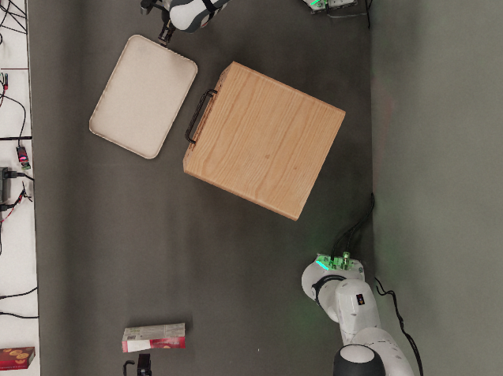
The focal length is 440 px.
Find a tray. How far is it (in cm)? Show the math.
Position in the image: (156, 102)
Edge pixels: (109, 80), (177, 113)
Span in pixels = √((177 - 109)² + (113 - 80)²) = 76 px
Real span ≈ 26.6 cm
Depth = focal length · real span / span in pixels = 440 · 26.6 / 76 = 154.0 cm
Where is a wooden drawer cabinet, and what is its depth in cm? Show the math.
Position in the image: (268, 131)
Edge pixels: (195, 110), (321, 167)
Span in pixels = √((321 - 195)² + (167 - 110)²) = 138 px
Real span ≈ 39.0 cm
Depth = focal length · real span / span in pixels = 440 · 39.0 / 138 = 124.3 cm
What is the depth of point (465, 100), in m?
1.071
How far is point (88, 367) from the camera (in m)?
1.592
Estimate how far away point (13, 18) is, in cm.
156.1
